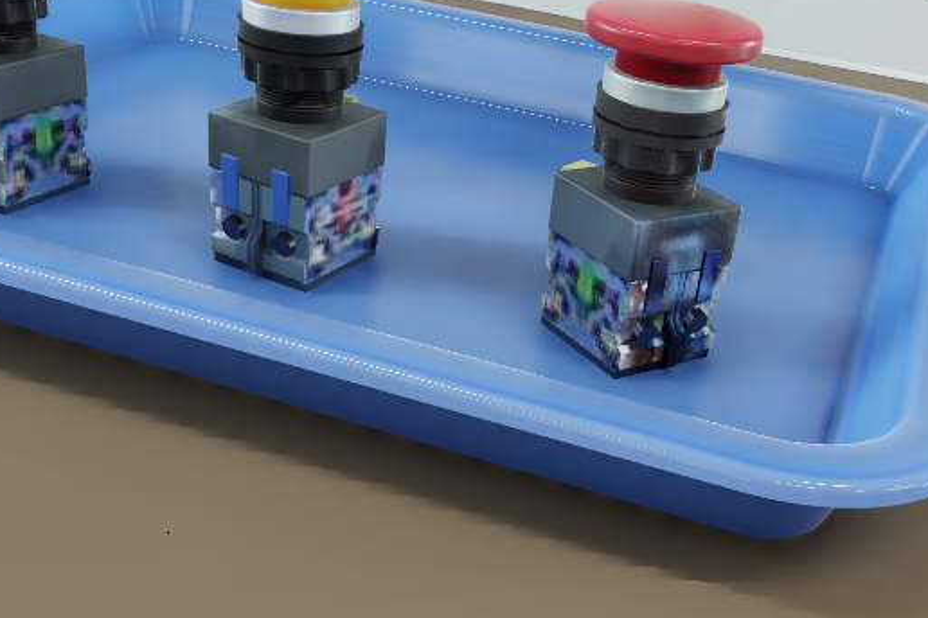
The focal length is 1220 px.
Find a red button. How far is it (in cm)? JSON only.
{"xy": [671, 101], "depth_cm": 25.0}
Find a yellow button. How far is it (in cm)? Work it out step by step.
Location: (304, 194)
Opposite edges: (209, 110), (382, 110)
Size in the image = 382 − 209 = 173 px
Real size ≈ 4.1 cm
Distance = focal length × real size ÷ size in the image = 1220 × 4.1 ÷ 173 = 28.9 cm
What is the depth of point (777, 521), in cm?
22.4
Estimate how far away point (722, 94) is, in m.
0.256
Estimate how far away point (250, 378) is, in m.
0.249
